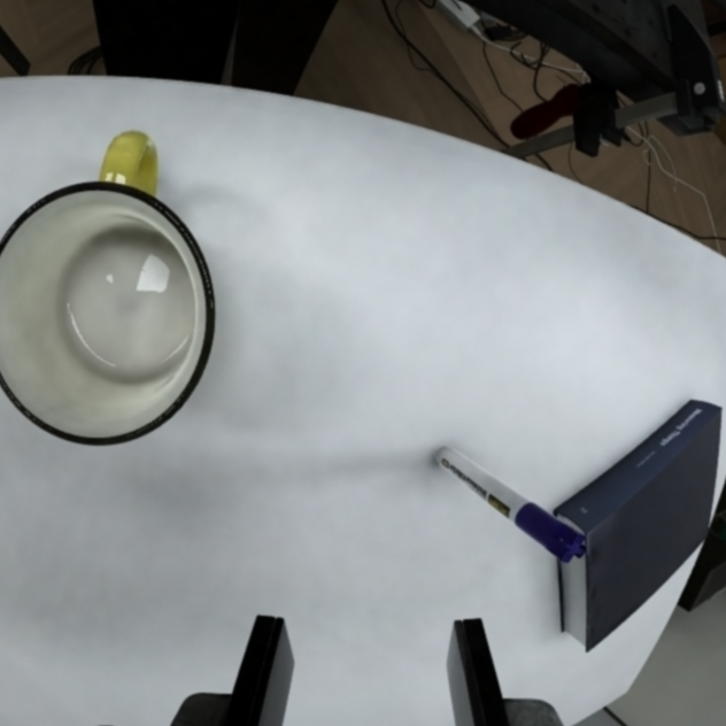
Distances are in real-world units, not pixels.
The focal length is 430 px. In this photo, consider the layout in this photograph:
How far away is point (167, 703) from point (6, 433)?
0.260 metres

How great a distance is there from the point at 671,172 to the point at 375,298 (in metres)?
1.765

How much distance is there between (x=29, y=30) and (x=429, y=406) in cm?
124.8

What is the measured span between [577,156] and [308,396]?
1.306 metres

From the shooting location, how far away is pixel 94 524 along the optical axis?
224mm

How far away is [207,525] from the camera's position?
248mm

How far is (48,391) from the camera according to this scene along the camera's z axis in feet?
0.472

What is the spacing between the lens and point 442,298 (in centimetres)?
26.9

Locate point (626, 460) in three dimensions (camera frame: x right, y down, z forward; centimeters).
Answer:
(25.5, 9.9, 35.6)

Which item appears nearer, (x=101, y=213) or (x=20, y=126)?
(x=101, y=213)

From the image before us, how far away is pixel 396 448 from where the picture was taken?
0.279 m

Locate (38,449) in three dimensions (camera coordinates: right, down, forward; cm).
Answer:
(-19.7, 5.5, 20.6)

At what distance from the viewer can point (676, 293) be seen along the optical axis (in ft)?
1.161

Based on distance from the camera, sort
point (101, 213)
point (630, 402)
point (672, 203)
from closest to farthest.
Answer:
point (101, 213) < point (630, 402) < point (672, 203)

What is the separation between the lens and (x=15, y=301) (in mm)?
133

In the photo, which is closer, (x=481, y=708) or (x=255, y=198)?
(x=481, y=708)

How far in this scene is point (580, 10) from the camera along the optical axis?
161 mm
